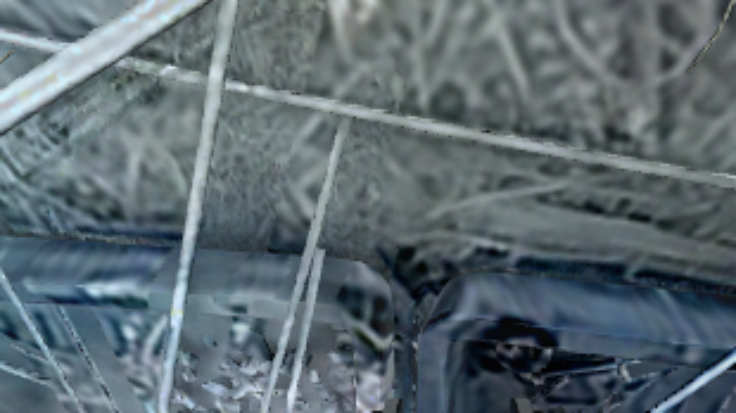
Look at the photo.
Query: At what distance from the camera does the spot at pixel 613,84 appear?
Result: 20.0 cm.
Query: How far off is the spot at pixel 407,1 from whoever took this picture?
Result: 21.7 cm.
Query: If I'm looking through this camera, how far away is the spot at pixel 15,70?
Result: 27.3 cm.
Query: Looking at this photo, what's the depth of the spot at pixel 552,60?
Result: 20.3 cm.
